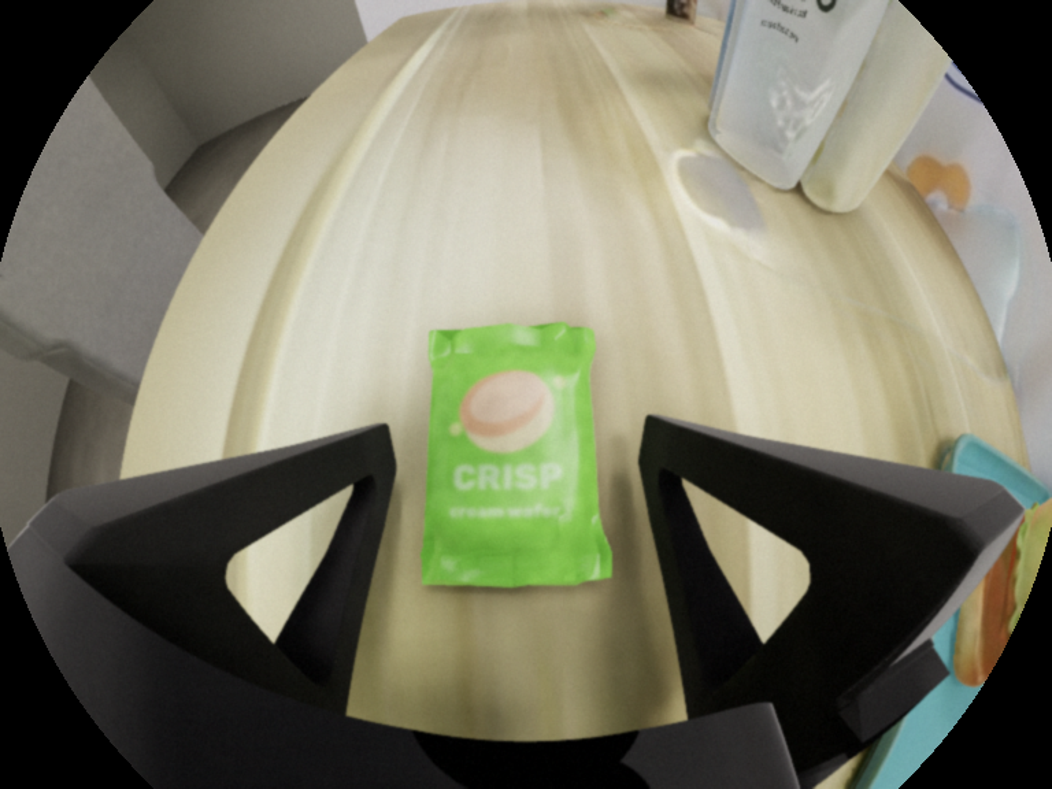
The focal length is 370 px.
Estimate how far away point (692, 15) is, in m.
0.266
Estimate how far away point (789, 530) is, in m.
0.034
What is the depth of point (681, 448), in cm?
6.6
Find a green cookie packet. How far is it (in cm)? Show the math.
Pixel: (530, 378)
Opposite edges: (427, 459), (595, 451)
Apparent size = √((595 - 427)² + (459 - 451)²) = 168 px
Physical size ≈ 4.4 cm
Distance = focal length × physical size / apparent size = 370 × 4.4 / 168 = 9.7 cm
